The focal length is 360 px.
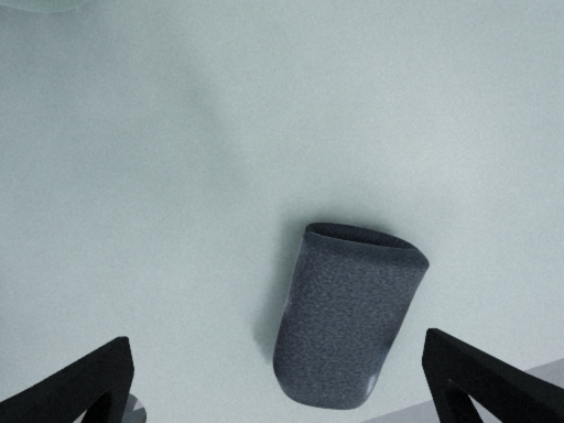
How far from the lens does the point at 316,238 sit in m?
0.212

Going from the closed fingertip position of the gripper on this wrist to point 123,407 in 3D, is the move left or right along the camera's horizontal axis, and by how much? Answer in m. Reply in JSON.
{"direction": "left", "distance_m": 0.044}

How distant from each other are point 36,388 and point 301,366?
183mm

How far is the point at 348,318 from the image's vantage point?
224 millimetres

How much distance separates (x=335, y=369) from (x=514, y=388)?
179 mm

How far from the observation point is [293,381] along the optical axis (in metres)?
0.236

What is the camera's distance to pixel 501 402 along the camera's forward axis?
7.5 centimetres

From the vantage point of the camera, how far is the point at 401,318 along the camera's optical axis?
23.0 centimetres

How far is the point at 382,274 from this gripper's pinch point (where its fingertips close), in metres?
0.112

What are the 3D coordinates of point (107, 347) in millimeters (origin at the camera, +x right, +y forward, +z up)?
(-47, 96, -36)

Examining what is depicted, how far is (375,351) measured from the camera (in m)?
0.240

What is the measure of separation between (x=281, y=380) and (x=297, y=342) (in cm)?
3.1

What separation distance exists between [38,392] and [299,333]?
0.175 m

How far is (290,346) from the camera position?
234mm

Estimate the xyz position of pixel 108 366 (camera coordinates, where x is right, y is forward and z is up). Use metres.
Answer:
(-0.045, 0.093, -0.040)

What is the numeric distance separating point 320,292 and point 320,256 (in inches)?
0.99

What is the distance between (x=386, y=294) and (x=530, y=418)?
0.148m

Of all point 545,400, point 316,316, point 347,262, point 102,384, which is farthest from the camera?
point 316,316

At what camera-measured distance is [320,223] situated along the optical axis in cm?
23.4

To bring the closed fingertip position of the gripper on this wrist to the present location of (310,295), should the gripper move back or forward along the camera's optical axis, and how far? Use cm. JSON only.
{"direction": "forward", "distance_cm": 11.0}

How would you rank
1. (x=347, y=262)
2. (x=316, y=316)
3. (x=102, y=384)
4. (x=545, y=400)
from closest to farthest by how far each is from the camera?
1. (x=545, y=400)
2. (x=102, y=384)
3. (x=347, y=262)
4. (x=316, y=316)

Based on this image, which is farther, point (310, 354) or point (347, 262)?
point (310, 354)

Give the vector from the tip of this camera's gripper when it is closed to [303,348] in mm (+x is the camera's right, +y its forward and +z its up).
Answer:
(15, 122, -46)

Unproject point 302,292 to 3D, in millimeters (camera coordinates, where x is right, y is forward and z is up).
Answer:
(13, 222, -50)

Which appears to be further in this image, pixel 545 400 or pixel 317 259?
pixel 317 259

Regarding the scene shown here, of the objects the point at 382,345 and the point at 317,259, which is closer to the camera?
the point at 317,259

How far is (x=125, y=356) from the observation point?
0.104 m
